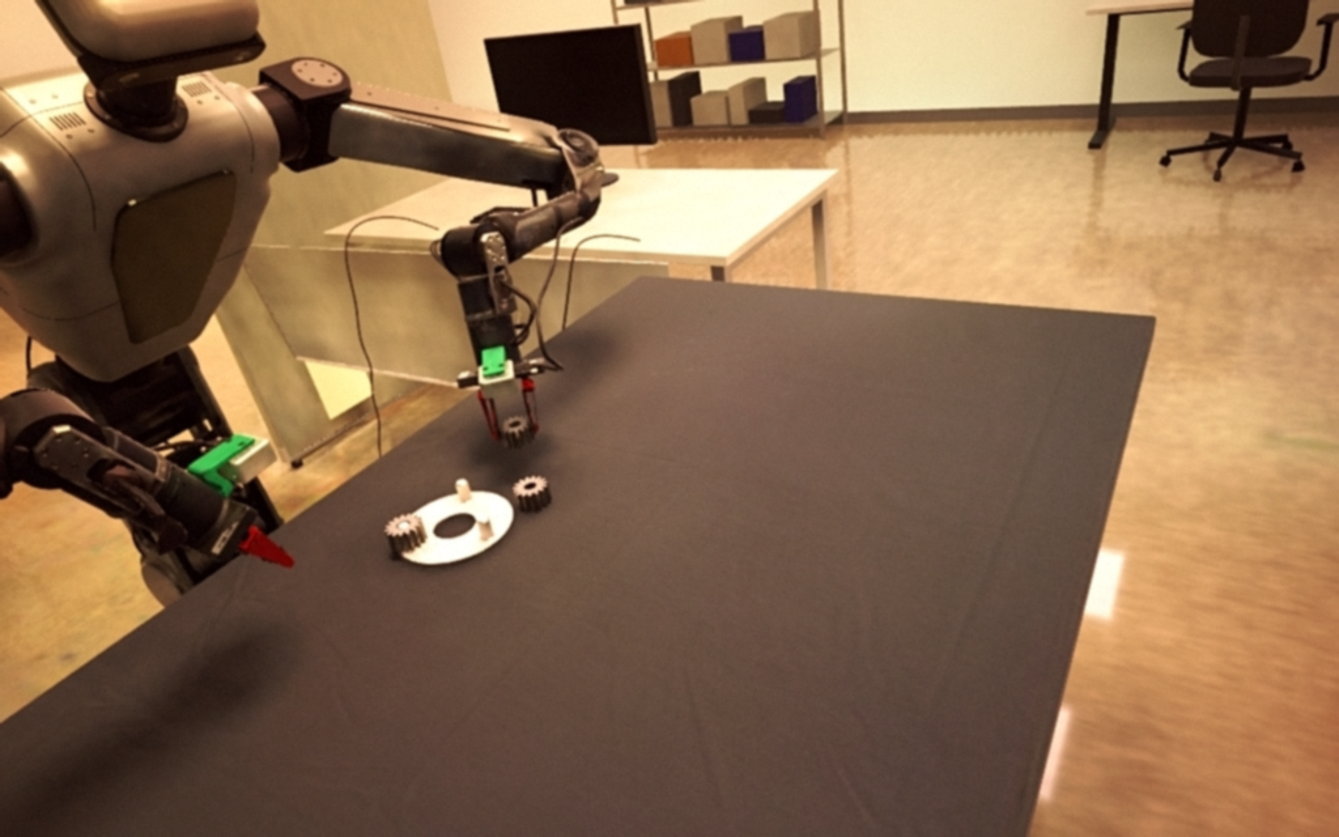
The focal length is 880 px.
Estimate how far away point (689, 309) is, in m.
1.520
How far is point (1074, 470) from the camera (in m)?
0.965
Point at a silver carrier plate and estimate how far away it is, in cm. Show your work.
Location: (477, 505)
Edges: (409, 563), (501, 497)
Span in the image = √((501 - 409)² + (563 - 497)²) = 113 px
True span ≈ 13.8 cm
Depth = focal length · true span / span in the image = 880 · 13.8 / 113 = 107.5 cm
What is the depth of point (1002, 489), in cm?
95.3
